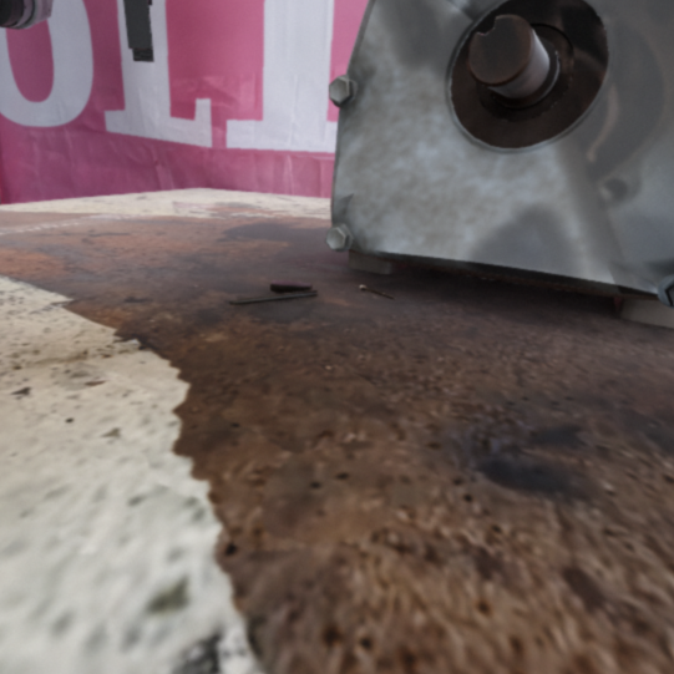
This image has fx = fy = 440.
Depth of the point at (638, 81) from the viewer in meters?
Answer:
The camera is 0.164 metres from the point at (638, 81).
Range to the point at (135, 396) in meters?
Answer:
That's 0.120 metres.
distance from camera to the point at (455, 487) in meters?
Answer:
I'd say 0.099 metres.
What depth does the camera see the point at (217, 334) at in meters?
Answer:
The depth is 0.164 metres.
Depth check: which is nearer the camera, the point at (14, 380) or the point at (373, 293)?
Answer:
I'd say the point at (14, 380).
What is the depth value of the point at (237, 528) in meters?
Answer:
Approximately 0.083 metres.
